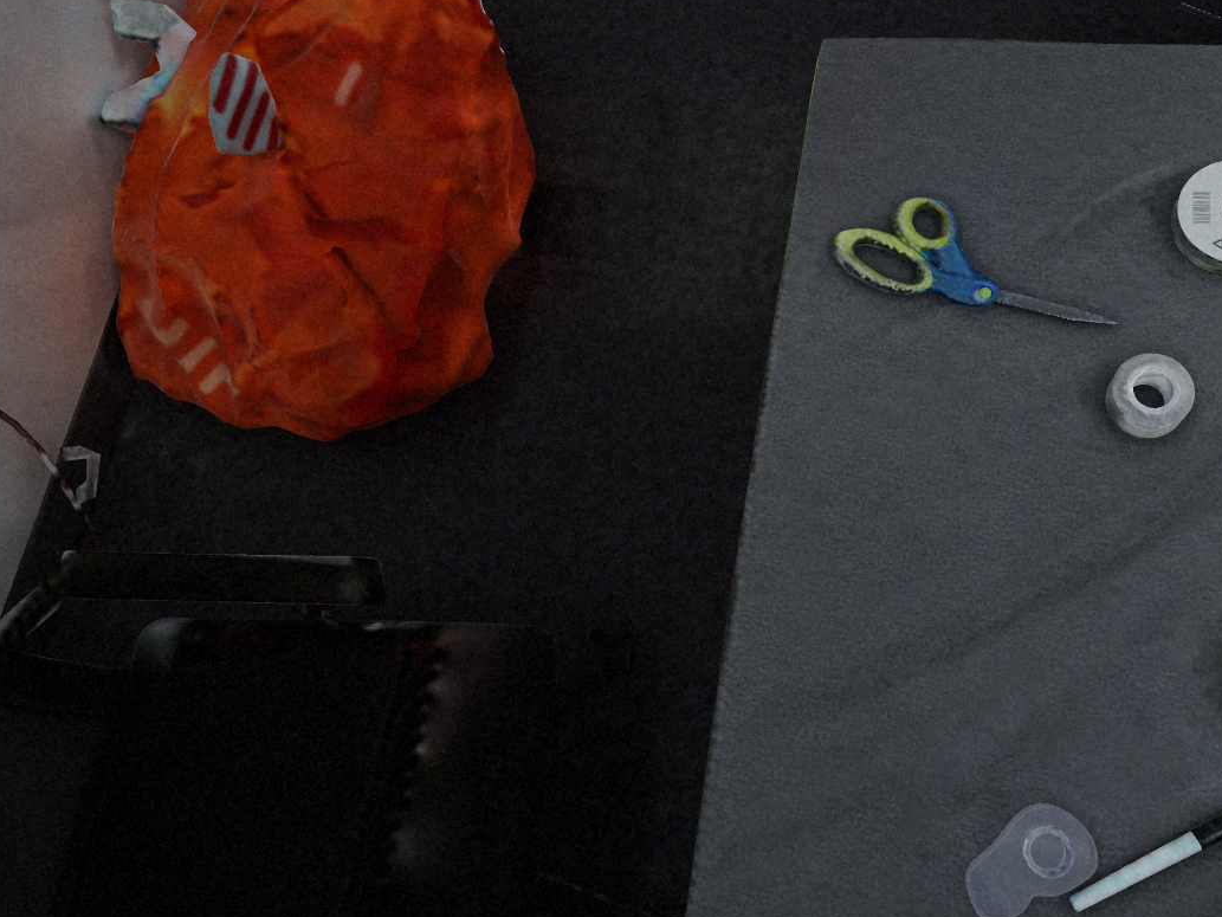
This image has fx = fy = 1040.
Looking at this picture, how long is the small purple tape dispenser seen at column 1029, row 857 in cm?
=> approx. 8.4 cm
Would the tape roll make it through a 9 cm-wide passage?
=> yes
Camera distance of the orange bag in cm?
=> approx. 142.2 cm
